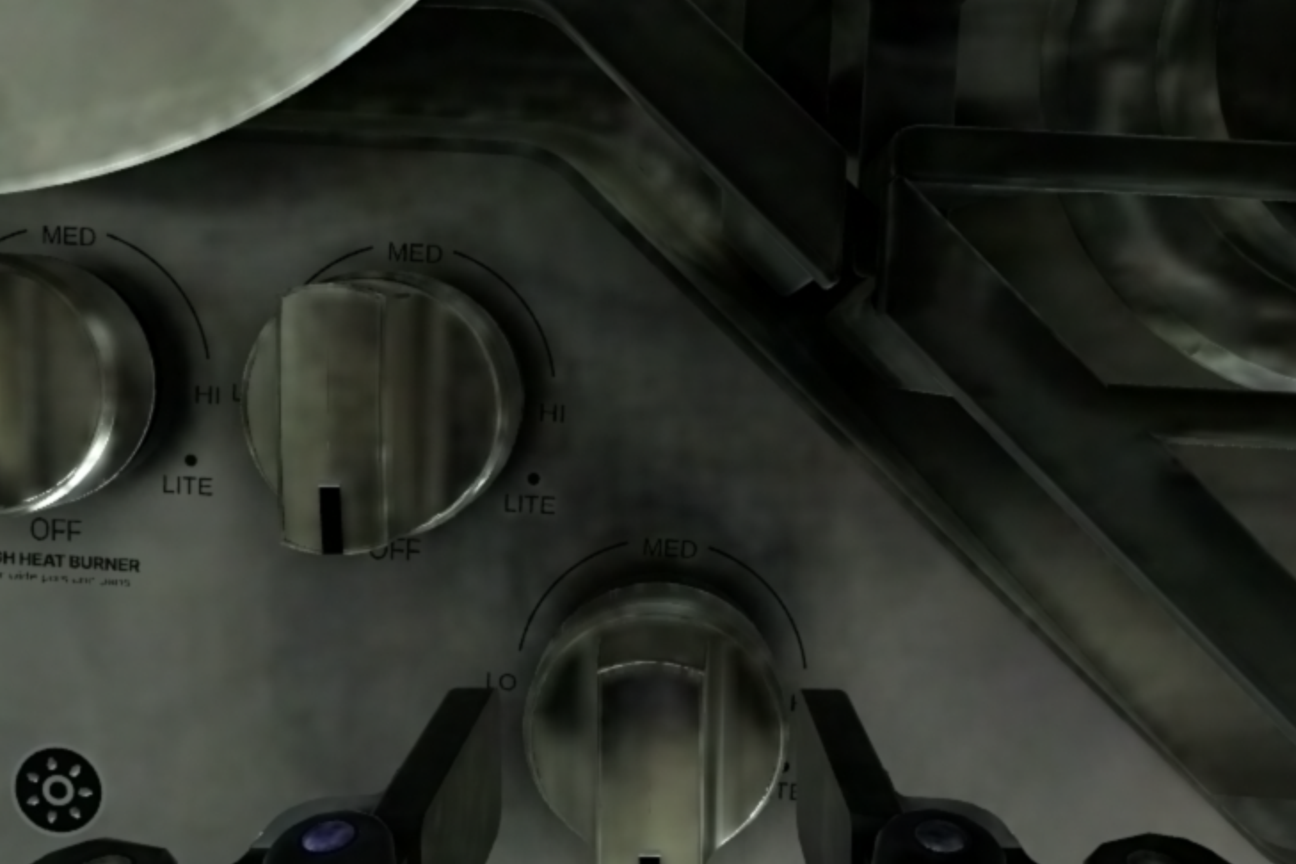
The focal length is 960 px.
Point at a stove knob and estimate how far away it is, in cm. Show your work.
Pixel: (690, 704)
Edges: (594, 597), (718, 848)
Size in pixels = sqrt((718 - 594)^2 + (848 - 597)^2) = 280 px
Physical size: about 4.3 cm
Depth = focal length * physical size / size in pixels = 960 * 4.3 / 280 = 14.7 cm
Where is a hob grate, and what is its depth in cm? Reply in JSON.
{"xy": [793, 191], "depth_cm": 14.0}
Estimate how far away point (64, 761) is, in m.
0.177
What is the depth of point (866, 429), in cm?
19.1
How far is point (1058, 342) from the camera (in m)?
0.135
